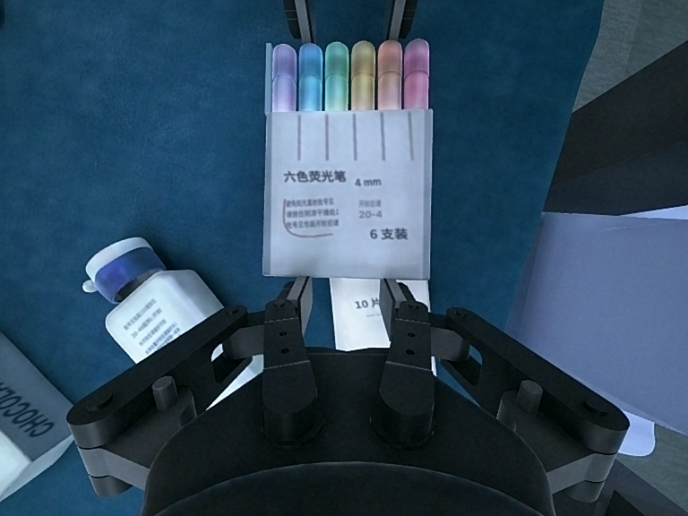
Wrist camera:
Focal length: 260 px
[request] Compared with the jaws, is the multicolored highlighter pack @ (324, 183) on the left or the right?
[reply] left
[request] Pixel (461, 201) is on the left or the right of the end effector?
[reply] My answer: right.
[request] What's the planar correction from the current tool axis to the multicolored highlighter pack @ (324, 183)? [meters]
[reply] Shift 0.012 meters to the left and 0.061 meters up.
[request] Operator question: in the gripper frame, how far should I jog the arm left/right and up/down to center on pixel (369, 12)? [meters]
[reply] The sideways and vertical offset from the gripper's axis to pixel (369, 12) is 0.021 meters to the right and 0.201 meters up.
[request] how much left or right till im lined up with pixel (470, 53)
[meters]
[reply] Roughly 0.109 meters to the right.
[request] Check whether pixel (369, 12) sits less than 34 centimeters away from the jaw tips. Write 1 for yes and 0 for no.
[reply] 1
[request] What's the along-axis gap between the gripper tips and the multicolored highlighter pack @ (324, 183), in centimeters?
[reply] 1.3 centimeters.
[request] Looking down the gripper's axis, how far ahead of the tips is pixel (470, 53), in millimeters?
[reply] It's 134 millimeters.
